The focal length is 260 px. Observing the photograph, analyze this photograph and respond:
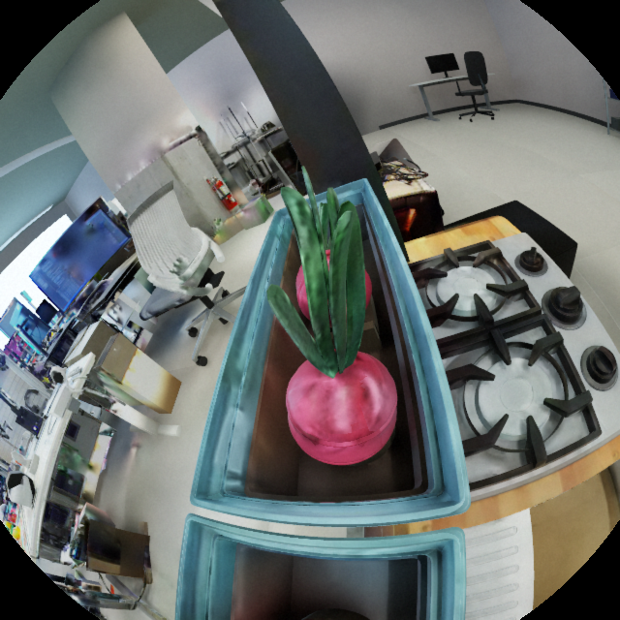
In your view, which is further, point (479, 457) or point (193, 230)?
point (193, 230)

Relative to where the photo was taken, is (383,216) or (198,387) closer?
(383,216)

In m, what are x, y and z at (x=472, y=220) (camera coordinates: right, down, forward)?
(0.706, -0.390, 0.922)

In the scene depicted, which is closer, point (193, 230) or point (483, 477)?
point (483, 477)

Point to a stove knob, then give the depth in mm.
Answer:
[597, 357], 125 mm

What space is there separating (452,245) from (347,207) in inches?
13.87

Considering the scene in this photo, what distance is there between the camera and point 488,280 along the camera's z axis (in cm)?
25.0

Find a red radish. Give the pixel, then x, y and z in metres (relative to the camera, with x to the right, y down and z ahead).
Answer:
(325,411), at (0.006, 0.035, 0.085)

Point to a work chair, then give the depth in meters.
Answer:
(178, 249), 1.120 meters

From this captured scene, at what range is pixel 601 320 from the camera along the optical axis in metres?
0.515

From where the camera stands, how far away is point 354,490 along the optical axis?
0.111 meters

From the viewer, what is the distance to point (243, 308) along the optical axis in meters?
0.155

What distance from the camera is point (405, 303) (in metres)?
0.119

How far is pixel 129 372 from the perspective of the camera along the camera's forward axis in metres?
1.072

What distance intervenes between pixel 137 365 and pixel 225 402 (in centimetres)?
136.1

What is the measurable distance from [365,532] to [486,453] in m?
0.124

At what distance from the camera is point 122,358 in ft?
3.465

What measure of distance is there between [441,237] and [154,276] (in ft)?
3.461

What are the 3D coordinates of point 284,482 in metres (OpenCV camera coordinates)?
(-0.014, 0.092, 0.116)

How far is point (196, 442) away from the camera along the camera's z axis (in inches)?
40.51
